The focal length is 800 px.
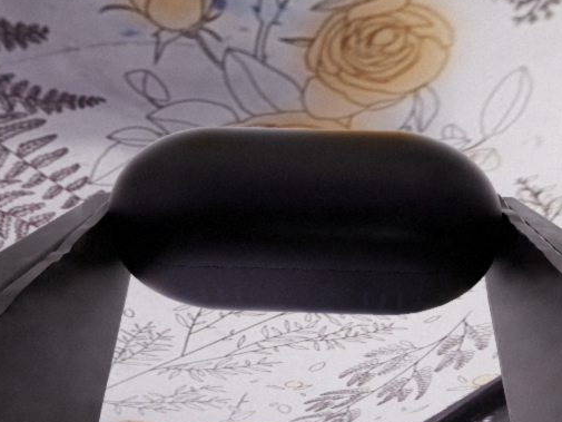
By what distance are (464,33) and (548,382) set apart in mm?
65

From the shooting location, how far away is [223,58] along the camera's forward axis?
0.490 ft

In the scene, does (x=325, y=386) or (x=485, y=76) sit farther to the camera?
(x=325, y=386)

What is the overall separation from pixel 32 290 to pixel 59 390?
0.066 ft

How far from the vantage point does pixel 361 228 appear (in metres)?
0.124

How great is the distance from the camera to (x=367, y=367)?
0.884 ft

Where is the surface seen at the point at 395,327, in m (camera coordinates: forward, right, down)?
(0.245, 0.035, 0.035)

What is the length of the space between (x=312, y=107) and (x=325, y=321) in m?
0.096

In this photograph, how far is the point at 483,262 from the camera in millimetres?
132

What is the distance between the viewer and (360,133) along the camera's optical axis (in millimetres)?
130

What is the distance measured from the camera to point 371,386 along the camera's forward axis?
28.3 cm

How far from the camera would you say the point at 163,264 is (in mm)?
133

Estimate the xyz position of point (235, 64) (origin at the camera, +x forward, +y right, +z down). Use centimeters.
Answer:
(15.0, -0.8, -2.8)

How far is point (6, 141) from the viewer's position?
17.0cm

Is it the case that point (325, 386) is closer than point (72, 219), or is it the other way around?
point (72, 219)

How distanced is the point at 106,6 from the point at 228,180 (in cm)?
4.0

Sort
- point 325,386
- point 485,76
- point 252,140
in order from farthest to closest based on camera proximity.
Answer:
point 325,386 > point 485,76 > point 252,140
